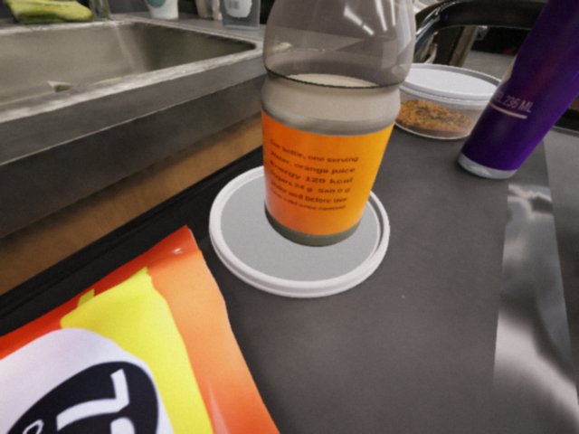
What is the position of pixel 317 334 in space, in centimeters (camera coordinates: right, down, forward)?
(1.3, 5.5, 11.5)

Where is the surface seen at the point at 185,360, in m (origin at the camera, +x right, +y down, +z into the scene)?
(-0.029, 0.040, 0.068)

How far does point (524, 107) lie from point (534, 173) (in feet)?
0.285

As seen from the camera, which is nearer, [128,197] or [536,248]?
[536,248]

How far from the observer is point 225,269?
138 millimetres

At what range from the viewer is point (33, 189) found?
0.494 feet

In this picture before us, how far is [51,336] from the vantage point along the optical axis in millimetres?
75

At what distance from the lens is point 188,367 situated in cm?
6.7

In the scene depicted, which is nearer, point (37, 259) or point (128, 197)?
point (37, 259)

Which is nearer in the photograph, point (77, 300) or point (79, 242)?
point (77, 300)

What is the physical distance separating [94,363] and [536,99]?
27.6 centimetres

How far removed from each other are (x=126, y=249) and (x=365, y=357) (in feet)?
0.468

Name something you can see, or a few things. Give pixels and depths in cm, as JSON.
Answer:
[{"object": "purple bottle", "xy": [497, 155], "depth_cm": 20.1}]

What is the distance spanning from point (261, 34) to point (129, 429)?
60.5 centimetres

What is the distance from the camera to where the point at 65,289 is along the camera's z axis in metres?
0.125

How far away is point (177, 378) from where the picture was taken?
0.210 feet

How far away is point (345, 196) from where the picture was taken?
115mm

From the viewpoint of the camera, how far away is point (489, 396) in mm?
100
